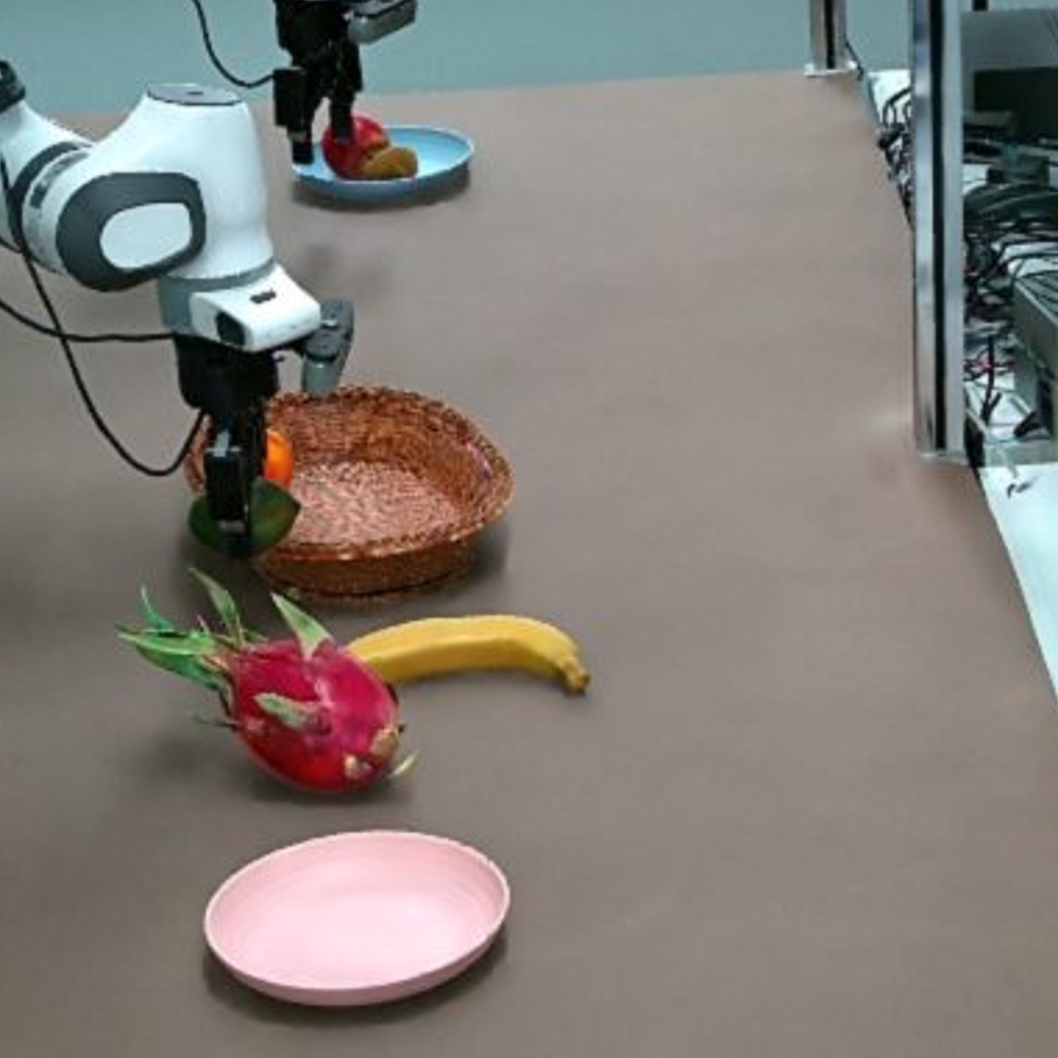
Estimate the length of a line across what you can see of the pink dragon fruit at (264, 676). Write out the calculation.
Actual size ≈ 9.6 cm
Edge pixels: (229, 726), (308, 615)
Size in pixels = √((308 - 229)² + (726 - 615)²) = 136 px
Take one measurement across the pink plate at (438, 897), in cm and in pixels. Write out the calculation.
Actual size ≈ 19.5 cm
Edge pixels: (203, 918), (503, 918)
Size in pixels = 503 - 203 = 300 px
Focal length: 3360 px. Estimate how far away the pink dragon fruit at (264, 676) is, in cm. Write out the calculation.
Depth = focal length · actual size / size in pixels = 3360 · 9.6 / 136 = 237.2 cm
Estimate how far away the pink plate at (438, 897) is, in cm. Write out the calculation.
Depth = focal length · actual size / size in pixels = 3360 · 19.5 / 300 = 218.4 cm
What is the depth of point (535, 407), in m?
3.05
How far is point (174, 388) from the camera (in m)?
3.13
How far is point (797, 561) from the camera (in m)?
2.73
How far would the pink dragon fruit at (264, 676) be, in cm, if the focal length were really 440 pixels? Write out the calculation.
Depth = focal length · actual size / size in pixels = 440 · 9.6 / 136 = 31.1 cm
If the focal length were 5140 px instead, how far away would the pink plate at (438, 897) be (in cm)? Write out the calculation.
Depth = focal length · actual size / size in pixels = 5140 · 19.5 / 300 = 334.1 cm
